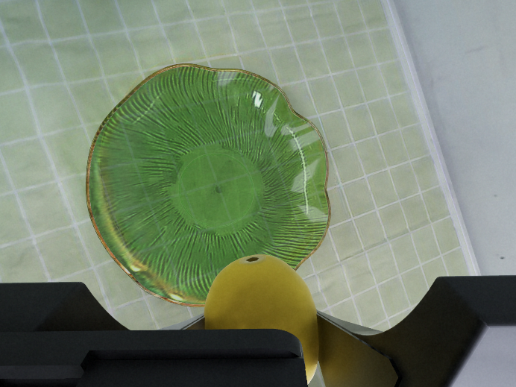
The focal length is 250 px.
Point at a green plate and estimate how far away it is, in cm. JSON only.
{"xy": [205, 189], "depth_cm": 27.5}
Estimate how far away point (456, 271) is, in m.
0.345
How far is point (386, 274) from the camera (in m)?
0.322
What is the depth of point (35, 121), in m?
0.247
